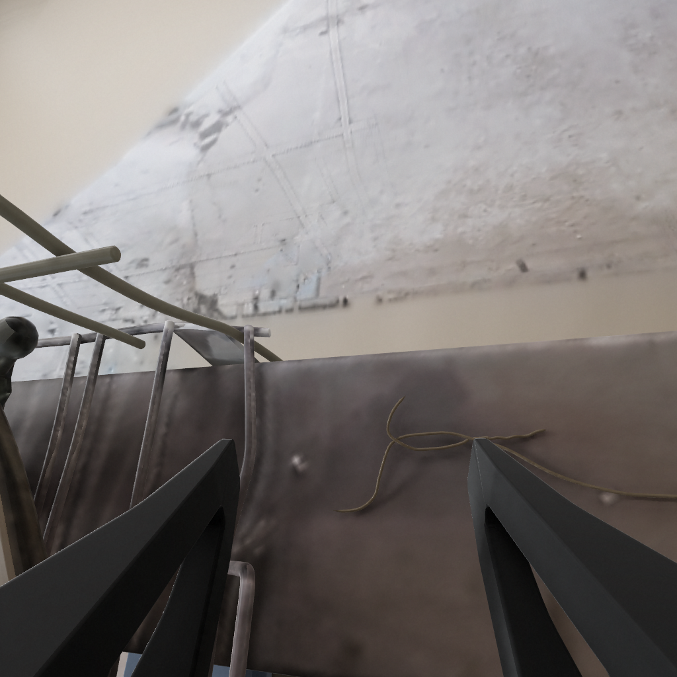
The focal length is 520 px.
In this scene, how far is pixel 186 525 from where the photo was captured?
8.3 centimetres

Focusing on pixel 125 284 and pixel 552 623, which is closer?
pixel 552 623

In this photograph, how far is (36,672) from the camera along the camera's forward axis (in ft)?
0.156

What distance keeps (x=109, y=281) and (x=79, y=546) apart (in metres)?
0.164

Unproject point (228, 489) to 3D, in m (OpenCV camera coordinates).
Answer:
(-0.023, 0.032, 0.109)

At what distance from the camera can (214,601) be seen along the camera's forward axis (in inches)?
3.92

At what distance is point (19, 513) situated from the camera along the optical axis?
254 mm

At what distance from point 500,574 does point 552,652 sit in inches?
0.56

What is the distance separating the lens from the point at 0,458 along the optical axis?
0.906 feet

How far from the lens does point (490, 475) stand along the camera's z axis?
0.325 feet

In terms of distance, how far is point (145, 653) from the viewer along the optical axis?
0.091 m

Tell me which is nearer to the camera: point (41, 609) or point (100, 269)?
point (41, 609)

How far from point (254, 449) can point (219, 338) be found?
7.5 centimetres

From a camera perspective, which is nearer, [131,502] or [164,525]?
[164,525]

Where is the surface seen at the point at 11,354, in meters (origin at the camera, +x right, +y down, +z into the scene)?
(-0.200, 0.009, 0.316)

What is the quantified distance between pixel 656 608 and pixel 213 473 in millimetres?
71

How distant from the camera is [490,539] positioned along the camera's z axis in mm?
102
